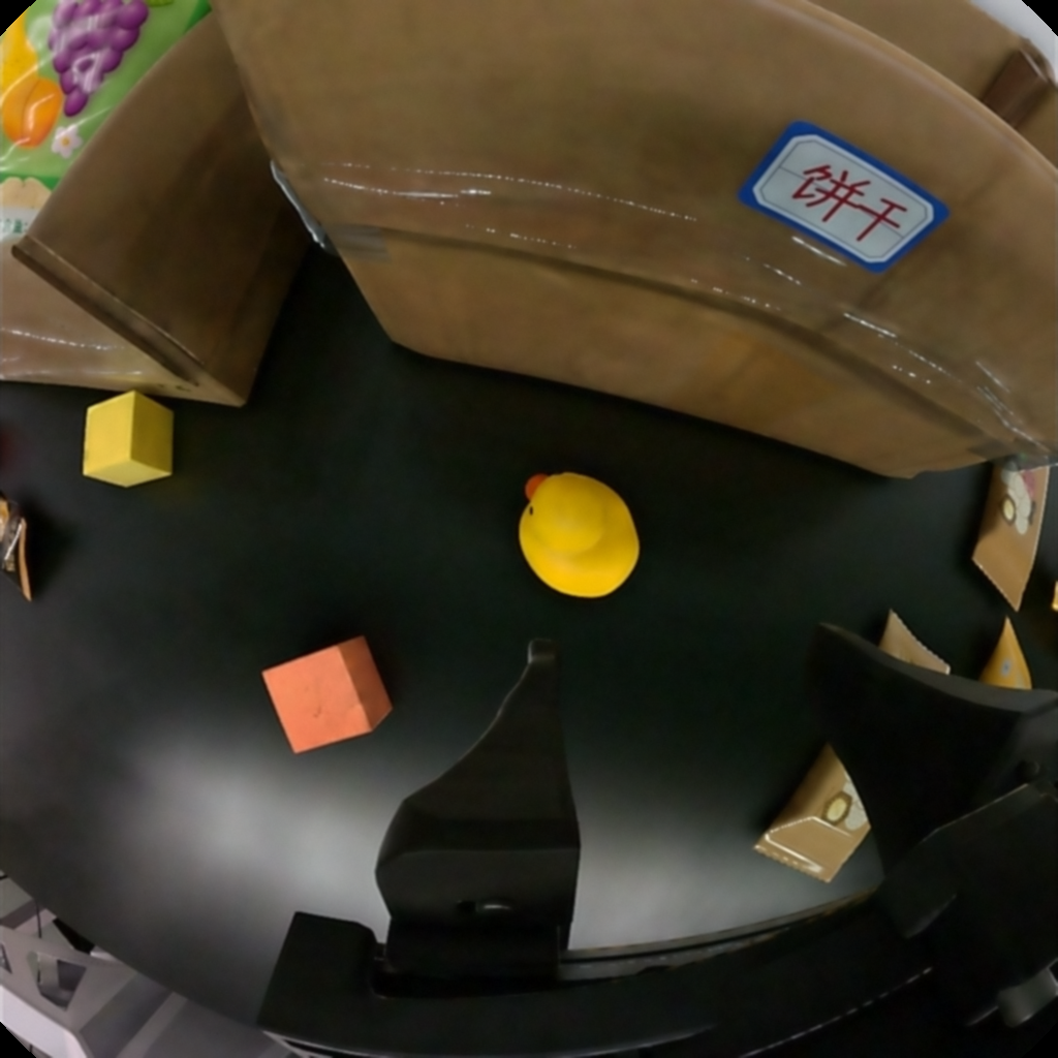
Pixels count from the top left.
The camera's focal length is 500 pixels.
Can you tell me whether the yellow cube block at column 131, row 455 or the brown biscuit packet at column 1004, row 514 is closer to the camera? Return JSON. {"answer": "yellow cube block"}
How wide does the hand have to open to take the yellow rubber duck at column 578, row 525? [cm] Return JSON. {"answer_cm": 4.7}
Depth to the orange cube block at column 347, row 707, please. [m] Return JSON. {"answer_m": 0.166}
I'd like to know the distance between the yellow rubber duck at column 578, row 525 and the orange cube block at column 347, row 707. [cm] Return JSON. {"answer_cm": 10.6}
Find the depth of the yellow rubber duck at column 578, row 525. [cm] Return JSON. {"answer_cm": 16.8}
